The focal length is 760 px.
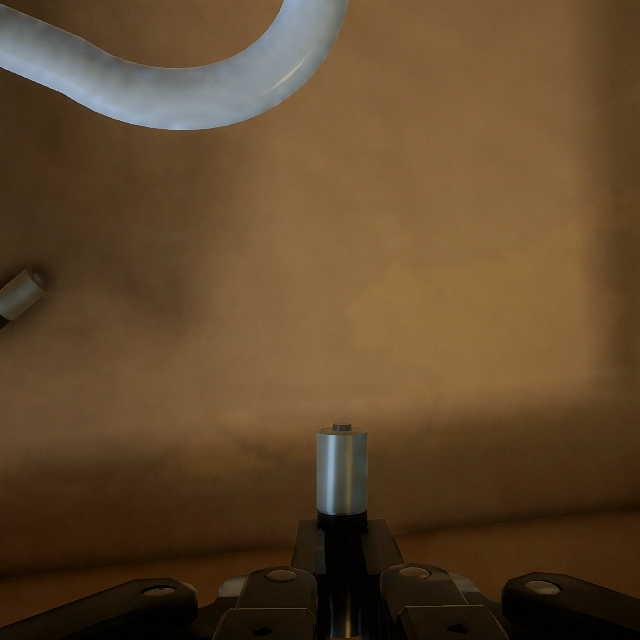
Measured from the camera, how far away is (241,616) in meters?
0.095

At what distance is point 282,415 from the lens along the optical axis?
0.916 feet

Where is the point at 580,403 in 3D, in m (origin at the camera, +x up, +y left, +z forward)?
(-0.030, -0.095, 0.278)

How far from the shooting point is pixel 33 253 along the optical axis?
10.60 inches

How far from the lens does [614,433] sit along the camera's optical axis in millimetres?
280

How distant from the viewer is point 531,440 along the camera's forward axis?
28.1 centimetres

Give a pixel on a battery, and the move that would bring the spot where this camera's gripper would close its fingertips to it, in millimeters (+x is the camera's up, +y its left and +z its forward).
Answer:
(20, 298), offset (60, 107, 97)

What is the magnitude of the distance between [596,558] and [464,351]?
0.081 m

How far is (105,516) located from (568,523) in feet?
0.562

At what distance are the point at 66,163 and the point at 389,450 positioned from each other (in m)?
0.154

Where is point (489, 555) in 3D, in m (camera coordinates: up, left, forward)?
(-0.081, -0.058, 0.262)

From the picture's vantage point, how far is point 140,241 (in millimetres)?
269

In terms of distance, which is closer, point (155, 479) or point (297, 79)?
point (297, 79)

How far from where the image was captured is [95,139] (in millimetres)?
263

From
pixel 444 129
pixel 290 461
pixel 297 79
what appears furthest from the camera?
pixel 290 461

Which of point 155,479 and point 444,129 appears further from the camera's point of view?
point 155,479

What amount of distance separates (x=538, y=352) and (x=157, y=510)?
15.2cm

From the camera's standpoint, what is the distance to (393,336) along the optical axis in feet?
0.900

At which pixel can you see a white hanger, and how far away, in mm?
(116, 98), 98 mm
